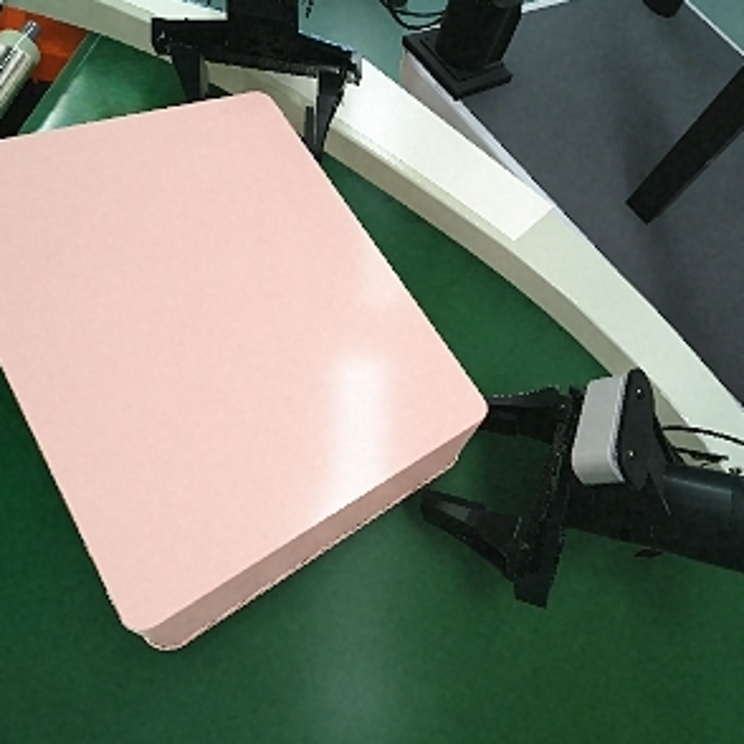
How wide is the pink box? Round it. around 22 cm
